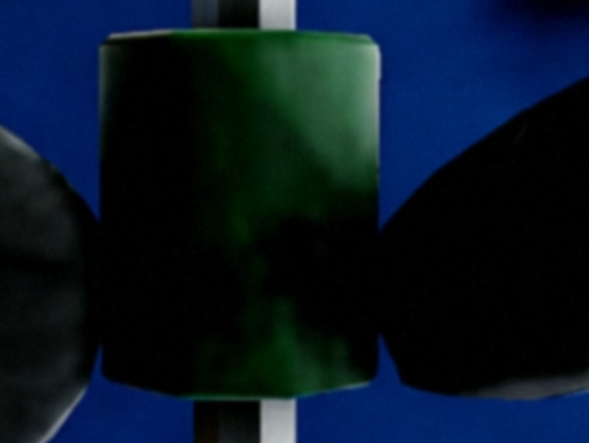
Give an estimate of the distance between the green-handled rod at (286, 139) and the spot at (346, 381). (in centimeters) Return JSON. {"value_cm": 1.7}
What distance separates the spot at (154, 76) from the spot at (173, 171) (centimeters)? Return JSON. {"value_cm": 0.6}
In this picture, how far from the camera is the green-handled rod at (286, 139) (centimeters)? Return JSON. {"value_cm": 8.8}
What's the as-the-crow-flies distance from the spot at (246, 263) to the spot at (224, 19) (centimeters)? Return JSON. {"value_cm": 1.7}
